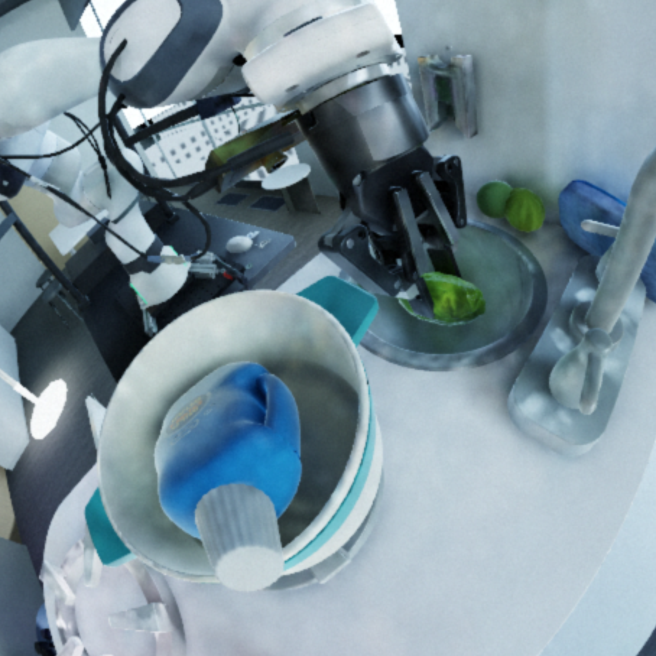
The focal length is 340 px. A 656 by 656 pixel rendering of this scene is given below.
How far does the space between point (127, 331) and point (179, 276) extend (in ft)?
0.793

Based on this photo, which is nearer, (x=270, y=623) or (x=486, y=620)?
(x=486, y=620)

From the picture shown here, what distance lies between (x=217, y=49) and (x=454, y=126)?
8.59 inches

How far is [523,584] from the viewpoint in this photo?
10.7cm

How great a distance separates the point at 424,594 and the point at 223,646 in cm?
11.6

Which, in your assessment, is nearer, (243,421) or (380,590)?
(243,421)

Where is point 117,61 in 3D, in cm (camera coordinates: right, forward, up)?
(-13.6, 13.5, 16.6)

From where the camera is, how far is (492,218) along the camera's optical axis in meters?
0.274

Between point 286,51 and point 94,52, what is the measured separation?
30.5 cm

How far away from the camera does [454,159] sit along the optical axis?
221 mm

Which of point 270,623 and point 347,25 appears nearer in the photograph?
point 347,25

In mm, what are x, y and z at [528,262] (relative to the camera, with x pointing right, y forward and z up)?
(156, 227, 52)

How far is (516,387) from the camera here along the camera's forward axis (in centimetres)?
15.8

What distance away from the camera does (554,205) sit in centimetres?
23.8

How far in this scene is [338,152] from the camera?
174 millimetres

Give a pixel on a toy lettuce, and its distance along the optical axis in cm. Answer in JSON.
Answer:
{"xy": [454, 308], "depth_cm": 23.5}

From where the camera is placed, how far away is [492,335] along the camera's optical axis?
255mm

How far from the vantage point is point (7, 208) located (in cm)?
70.1
